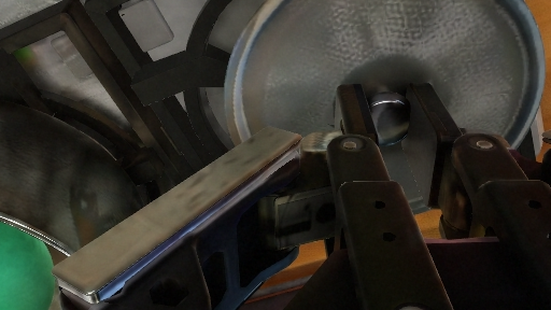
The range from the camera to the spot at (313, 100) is 16.8 centimetres.
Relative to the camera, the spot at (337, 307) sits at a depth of 8.4 centimetres.
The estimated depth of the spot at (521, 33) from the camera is 15.5 centimetres.
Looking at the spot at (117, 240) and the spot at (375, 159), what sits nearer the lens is the spot at (117, 240).
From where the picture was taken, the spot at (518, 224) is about 9.0 centimetres away.
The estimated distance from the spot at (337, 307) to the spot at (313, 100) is 9.4 centimetres.
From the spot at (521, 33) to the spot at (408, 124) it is 4.1 centimetres.
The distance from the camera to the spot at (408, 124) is 16.1 centimetres.
